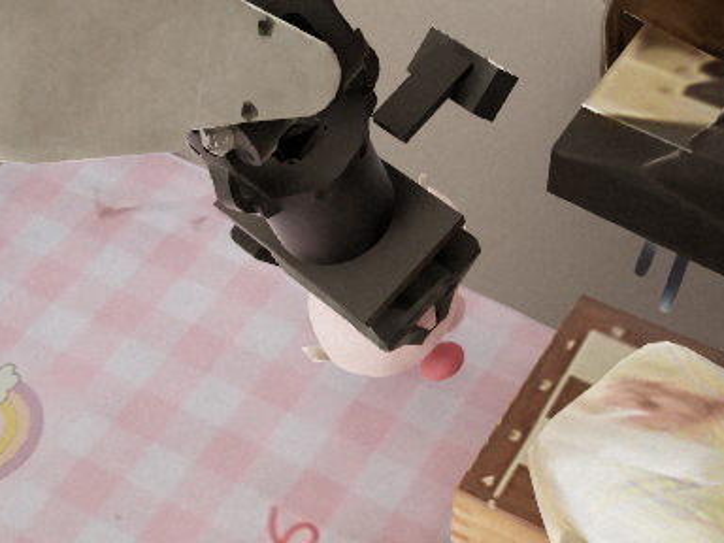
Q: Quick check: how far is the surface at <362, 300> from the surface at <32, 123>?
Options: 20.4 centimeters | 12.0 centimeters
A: 20.4 centimeters
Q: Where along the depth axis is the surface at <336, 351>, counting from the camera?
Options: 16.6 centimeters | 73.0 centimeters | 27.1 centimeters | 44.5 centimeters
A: 73.0 centimeters
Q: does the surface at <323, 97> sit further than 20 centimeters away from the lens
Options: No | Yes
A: Yes
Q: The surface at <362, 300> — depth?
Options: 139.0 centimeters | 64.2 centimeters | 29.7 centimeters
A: 64.2 centimeters
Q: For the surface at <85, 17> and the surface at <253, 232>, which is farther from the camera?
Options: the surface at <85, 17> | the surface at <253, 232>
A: the surface at <253, 232>
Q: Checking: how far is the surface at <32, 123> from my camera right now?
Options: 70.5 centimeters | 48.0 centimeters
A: 48.0 centimeters
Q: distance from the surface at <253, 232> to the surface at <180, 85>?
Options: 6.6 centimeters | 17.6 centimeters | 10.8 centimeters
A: 17.6 centimeters
